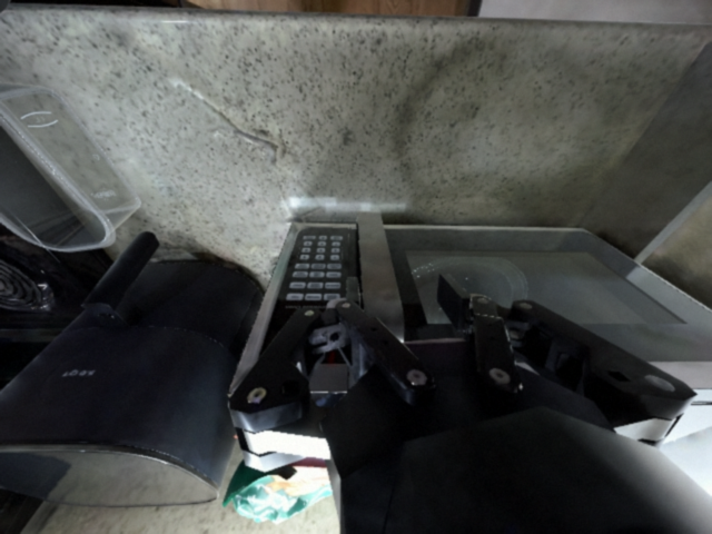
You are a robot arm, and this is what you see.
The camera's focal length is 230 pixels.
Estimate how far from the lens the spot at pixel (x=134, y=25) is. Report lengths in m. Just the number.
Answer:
0.243
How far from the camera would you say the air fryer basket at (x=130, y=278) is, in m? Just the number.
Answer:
0.319
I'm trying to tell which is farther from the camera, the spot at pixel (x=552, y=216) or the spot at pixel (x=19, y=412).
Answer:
spot at pixel (x=552, y=216)
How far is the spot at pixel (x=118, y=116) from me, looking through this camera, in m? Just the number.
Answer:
0.293
